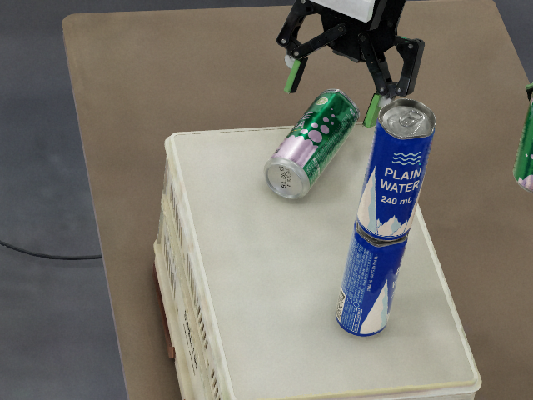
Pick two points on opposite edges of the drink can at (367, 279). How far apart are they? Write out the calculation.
True size ≈ 5.2 cm
Edges: (343, 273), (396, 286)
Size in pixels = √((396 − 343)² + (286 − 273)²) = 55 px
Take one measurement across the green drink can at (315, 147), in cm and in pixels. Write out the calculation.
True size ≈ 5.2 cm
Edges: (291, 129), (331, 159)
Size in pixels = √((331 − 291)² + (159 − 129)²) = 50 px
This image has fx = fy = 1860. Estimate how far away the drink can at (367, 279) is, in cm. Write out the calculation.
Depth = focal length × true size ÷ size in pixels = 1860 × 5.2 ÷ 55 = 175.9 cm
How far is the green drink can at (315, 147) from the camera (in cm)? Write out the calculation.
Depth = focal length × true size ÷ size in pixels = 1860 × 5.2 ÷ 50 = 193.4 cm
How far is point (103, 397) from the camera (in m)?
3.11
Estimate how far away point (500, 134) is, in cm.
236.1
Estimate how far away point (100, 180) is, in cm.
222.4
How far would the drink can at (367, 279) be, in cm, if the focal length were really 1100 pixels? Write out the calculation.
Depth = focal length × true size ÷ size in pixels = 1100 × 5.2 ÷ 55 = 104.0 cm
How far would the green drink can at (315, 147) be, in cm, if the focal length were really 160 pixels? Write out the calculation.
Depth = focal length × true size ÷ size in pixels = 160 × 5.2 ÷ 50 = 16.6 cm
